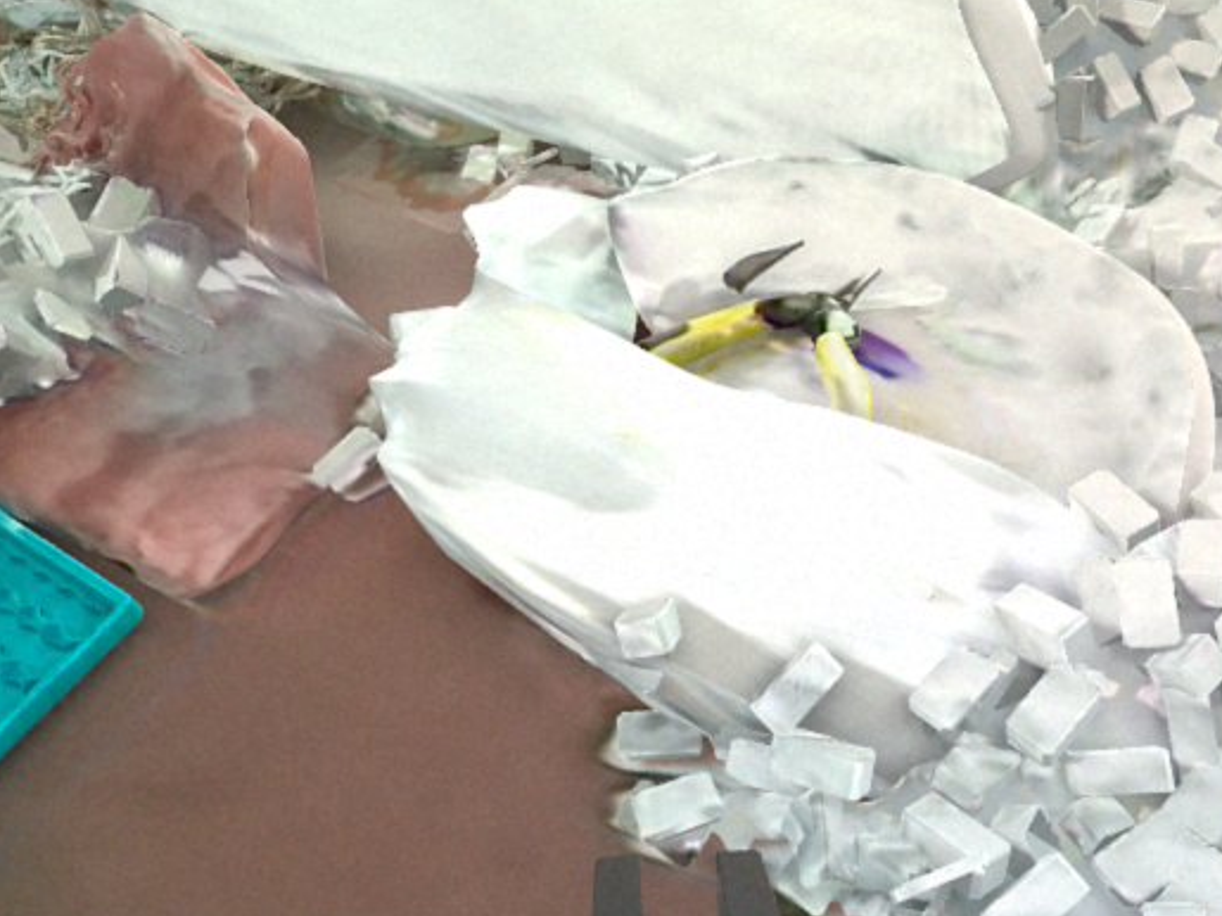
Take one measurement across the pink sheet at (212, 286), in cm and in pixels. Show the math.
Actual span ≈ 17.1 cm
Edge pixels: (80, 545), (291, 134)
Apparent span = √((291 - 80)² + (545 - 134)²) = 462 px
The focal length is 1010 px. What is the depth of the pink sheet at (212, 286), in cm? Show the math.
Depth = focal length × actual span / apparent span = 1010 × 17.1 / 462 = 37.4 cm
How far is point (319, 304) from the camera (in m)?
0.402
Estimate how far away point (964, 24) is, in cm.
41.7
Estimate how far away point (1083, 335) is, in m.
0.385
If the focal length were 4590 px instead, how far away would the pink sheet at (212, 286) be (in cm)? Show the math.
Depth = focal length × actual span / apparent span = 4590 × 17.1 / 462 = 169.9 cm
